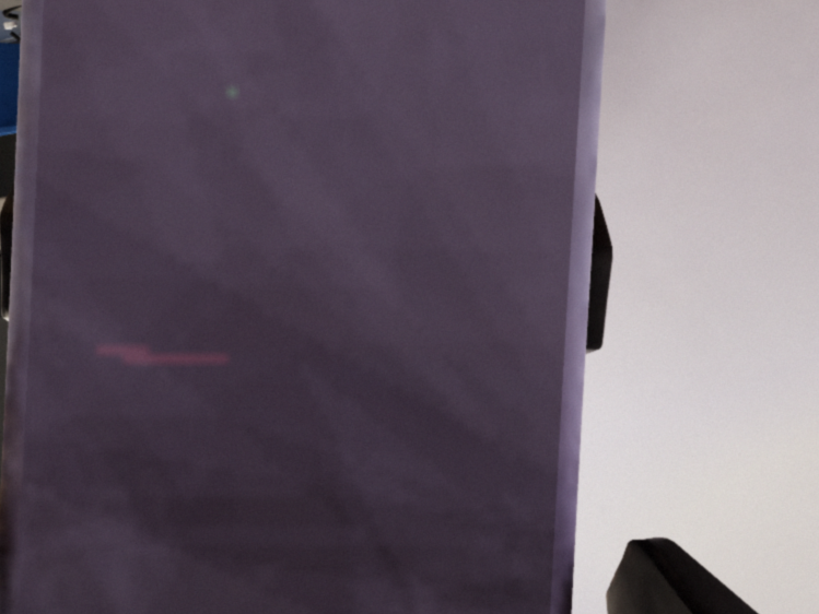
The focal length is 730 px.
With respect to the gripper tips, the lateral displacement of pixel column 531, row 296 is 3 cm right.
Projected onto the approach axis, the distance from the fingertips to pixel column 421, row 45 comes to 3 cm.
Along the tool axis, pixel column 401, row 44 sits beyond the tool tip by 3 cm.
